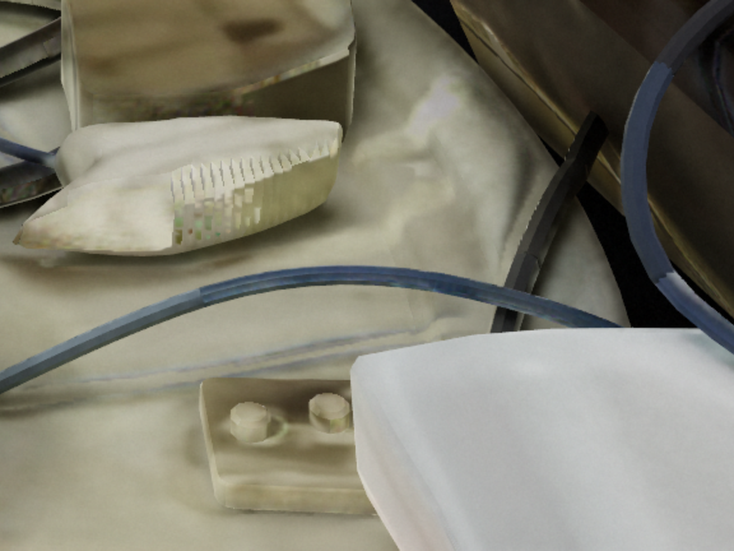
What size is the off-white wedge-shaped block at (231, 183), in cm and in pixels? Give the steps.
Physical size ≈ 5.1 cm
Edge pixels: (58, 191), (336, 179)
Size in pixels = sqrt((336 - 58)^2 + (191 - 179)^2) = 278 px
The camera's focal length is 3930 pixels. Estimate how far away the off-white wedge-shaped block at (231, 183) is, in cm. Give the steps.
Distance = focal length * physical size / size in pixels = 3930 * 5.1 / 278 = 72.1 cm
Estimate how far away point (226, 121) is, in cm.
70.3
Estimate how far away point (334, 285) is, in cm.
67.1
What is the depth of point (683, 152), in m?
0.695
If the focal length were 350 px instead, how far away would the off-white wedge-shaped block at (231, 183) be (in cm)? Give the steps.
Distance = focal length * physical size / size in pixels = 350 * 5.1 / 278 = 6.4 cm
